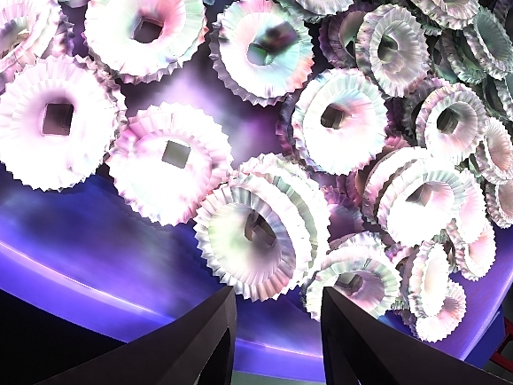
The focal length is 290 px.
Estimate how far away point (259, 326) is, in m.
0.139
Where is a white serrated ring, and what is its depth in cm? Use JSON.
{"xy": [345, 138], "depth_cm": 17.8}
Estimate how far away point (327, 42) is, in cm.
16.6
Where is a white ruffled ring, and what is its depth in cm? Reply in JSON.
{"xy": [277, 265], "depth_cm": 13.1}
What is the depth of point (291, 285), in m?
0.135
